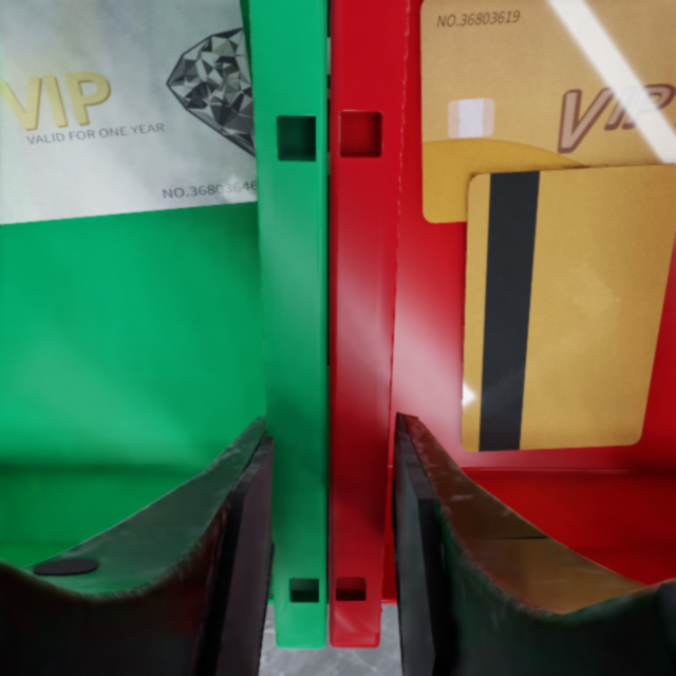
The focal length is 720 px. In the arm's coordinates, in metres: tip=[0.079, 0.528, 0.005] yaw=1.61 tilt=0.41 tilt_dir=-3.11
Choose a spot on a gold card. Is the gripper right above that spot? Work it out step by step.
Gold card: pixel (537, 296)
Where the gripper would land: (337, 278)
Offset right in the picture ~ 0.054 m
Offset up in the picture ~ -0.001 m
Picture right, in the arm's axes = (cos(yaw), sin(yaw)) = (cos(1.61), sin(1.61)) = (-0.039, 0.999)
Picture up, in the arm's axes = (-sin(yaw), cos(yaw)) = (-0.999, -0.039)
Move = offset right * picture right + offset up * picture up = 0.054 * (-0.039, 0.999) + (-0.001) * (-0.999, -0.039) = (-0.001, 0.054) m
Target = tip + move = (0.079, 0.528) + (-0.001, 0.054) = (0.078, 0.582) m
Length of the move = sqrt((-0.001)**2 + 0.054**2) = 0.054 m
Lined up (within 0.02 m)? 0.054 >= 0.02, so no
